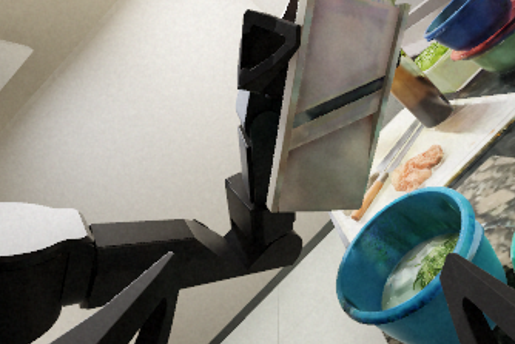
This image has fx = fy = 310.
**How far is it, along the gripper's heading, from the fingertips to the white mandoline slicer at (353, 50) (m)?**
Still 0.160 m.

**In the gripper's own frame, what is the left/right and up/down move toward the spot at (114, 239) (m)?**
The sideways and vertical offset from the gripper's axis to the spot at (114, 239) is 0.208 m left and 0.172 m down.

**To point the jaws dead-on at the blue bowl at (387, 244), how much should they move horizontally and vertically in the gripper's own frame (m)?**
The in-plane displacement from the gripper axis to the blue bowl at (387, 244) amounts to 0.126 m right and 0.208 m down.

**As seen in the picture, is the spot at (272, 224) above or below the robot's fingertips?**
In the picture, the spot at (272, 224) is above the robot's fingertips.

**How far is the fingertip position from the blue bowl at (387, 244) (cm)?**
That's about 32.6 cm.

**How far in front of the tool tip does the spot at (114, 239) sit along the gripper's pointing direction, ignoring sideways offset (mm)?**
Estimated 189 mm.

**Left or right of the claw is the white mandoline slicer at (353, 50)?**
Looks like right.

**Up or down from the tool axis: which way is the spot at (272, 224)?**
In gripper coordinates, the vertical direction toward the spot at (272, 224) is down.

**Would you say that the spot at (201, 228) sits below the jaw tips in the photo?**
No.

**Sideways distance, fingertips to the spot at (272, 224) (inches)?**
My estimate is 1.1 in left.

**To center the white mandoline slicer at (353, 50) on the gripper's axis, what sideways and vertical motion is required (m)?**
Move the gripper 0.042 m right and 0.048 m up.

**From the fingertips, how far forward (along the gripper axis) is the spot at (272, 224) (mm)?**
Approx. 288 mm.

